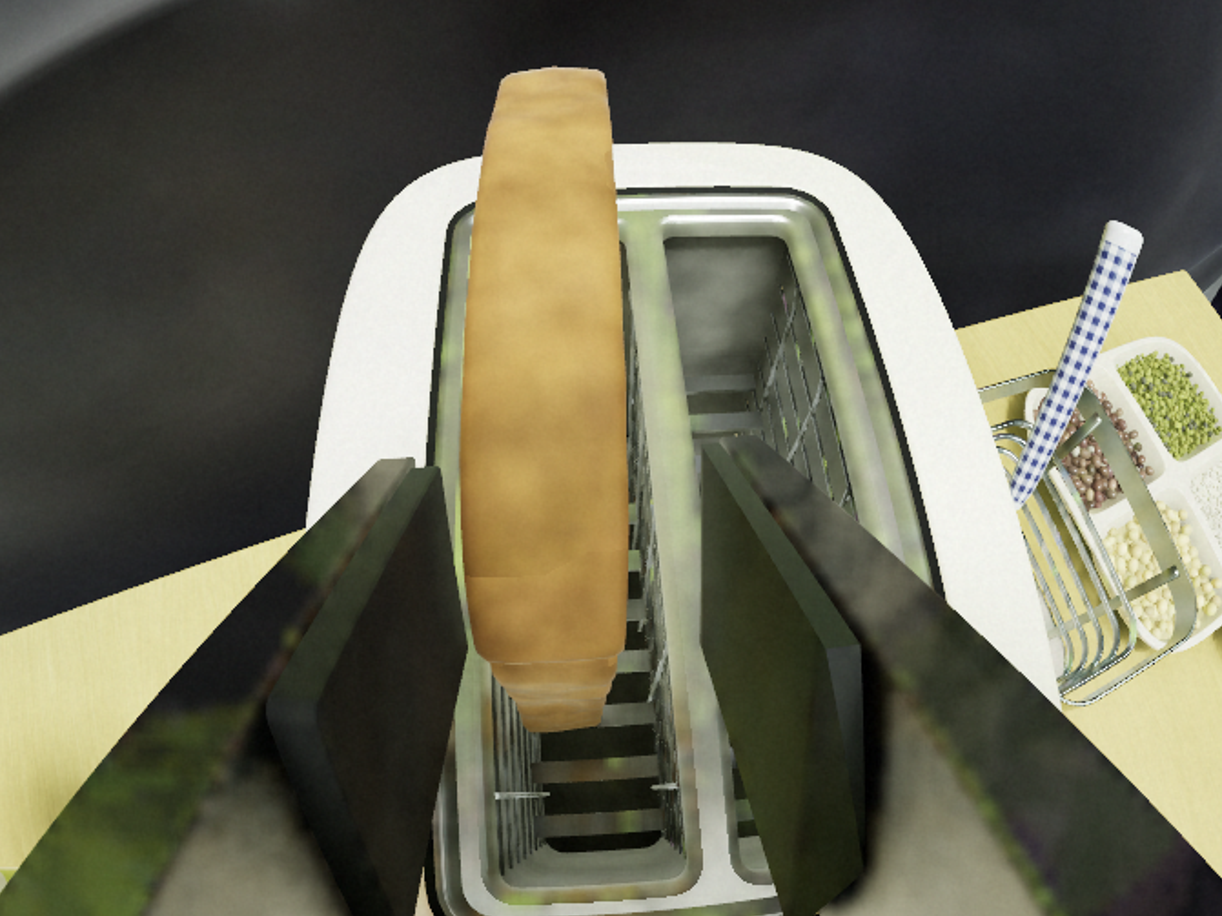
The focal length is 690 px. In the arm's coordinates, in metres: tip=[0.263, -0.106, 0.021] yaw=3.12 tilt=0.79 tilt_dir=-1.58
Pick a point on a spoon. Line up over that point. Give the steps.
Spoon: pixel (1115, 257)
Where the gripper would land: (596, 683)
Gap right in the picture ≈ 0.167 m
Gap up in the picture ≈ 0.099 m
Picture right, in the arm's axes = (cos(yaw), sin(yaw)) = (cos(3.12), sin(3.12)) = (-1.000, 0.022)
Picture up, in the arm's axes = (-sin(yaw), cos(yaw)) = (-0.022, -1.000)
Move = gap right × picture right + gap up × picture up = 0.167 × (-1.000, 0.022) + 0.099 × (-0.022, -1.000) = (-0.169, -0.095) m
New position = tip + move = (0.263, -0.106) + (-0.169, -0.095) = (0.094, -0.201) m
Distance to move = √((-0.169)² + (-0.095)²) = 0.194 m
Already lined up (within 0.02 m)? 0.194 ≥ 0.02, so no
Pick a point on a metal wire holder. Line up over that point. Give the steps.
Metal wire holder: pixel (1182, 631)
Where the gripper would land: (596, 683)
Gap right in the picture ≈ 0.182 m
Gap up in the picture ≈ -0.010 m (measured parallel to the ground, though from here the point appears above the landing spot)
Picture right, in the arm's axes = (cos(yaw), sin(yaw)) = (cos(3.12), sin(3.12)) = (-1.000, 0.022)
Picture up, in the arm's axes = (-sin(yaw), cos(yaw)) = (-0.022, -1.000)
Move = gap right × picture right + gap up × picture up = 0.182 × (-1.000, 0.022) + (-0.010) × (-0.022, -1.000) = (-0.182, 0.014) m
New position = tip + move = (0.263, -0.106) + (-0.182, 0.014) = (0.081, -0.092) m
Distance to move = √((-0.182)² + 0.014²) = 0.183 m
Already lined up (within 0.02 m)? 0.183 ≥ 0.02, so no
